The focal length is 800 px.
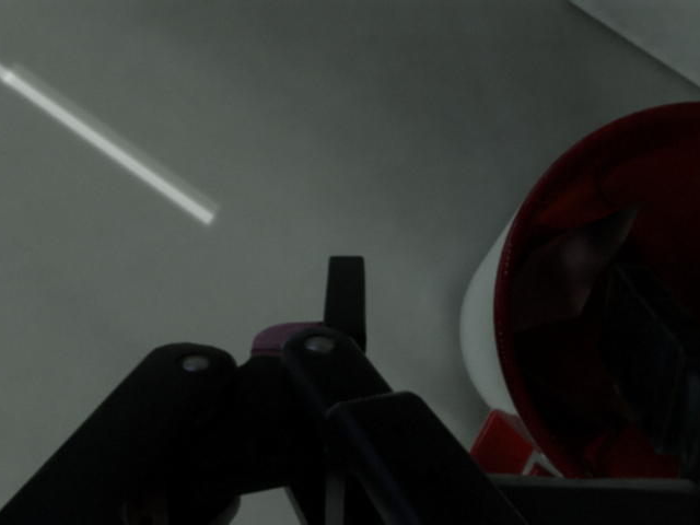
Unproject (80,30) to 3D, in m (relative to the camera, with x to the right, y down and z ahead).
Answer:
(-0.097, -0.083, 0.284)

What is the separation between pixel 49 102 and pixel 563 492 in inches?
9.60

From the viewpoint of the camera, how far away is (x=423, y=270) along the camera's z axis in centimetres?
27.5

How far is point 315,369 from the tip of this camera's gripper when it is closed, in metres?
0.066

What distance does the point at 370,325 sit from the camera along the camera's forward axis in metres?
0.273

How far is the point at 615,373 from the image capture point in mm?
161

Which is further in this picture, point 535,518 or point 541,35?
point 541,35

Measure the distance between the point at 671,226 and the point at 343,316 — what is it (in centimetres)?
13.8

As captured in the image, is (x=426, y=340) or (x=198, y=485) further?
(x=426, y=340)

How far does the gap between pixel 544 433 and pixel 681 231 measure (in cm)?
10.4

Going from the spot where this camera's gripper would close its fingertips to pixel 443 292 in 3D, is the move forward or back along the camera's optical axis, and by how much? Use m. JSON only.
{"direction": "forward", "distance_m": 0.103}

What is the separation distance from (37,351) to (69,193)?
56 mm

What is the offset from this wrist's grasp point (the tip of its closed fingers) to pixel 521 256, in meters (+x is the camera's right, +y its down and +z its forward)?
(0.030, -0.009, 0.097)

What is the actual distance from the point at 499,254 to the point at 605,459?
85mm

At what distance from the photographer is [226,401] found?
0.375 feet

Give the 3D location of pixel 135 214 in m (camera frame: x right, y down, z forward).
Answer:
(-0.075, -0.017, 0.278)

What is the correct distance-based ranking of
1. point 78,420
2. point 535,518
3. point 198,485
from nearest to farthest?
point 535,518, point 198,485, point 78,420

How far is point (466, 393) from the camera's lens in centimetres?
27.1

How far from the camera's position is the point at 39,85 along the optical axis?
11.12 inches

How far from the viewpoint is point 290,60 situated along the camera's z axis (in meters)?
0.283

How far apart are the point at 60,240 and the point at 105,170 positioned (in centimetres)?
2.9

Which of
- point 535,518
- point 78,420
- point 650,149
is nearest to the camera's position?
point 535,518

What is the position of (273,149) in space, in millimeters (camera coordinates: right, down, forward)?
(-27, -40, 280)

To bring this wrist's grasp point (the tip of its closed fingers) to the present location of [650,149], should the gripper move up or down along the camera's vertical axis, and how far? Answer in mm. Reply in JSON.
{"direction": "up", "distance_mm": 33}

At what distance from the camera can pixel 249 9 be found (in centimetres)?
28.5

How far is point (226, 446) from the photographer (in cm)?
11.7

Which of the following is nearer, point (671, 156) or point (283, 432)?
point (283, 432)
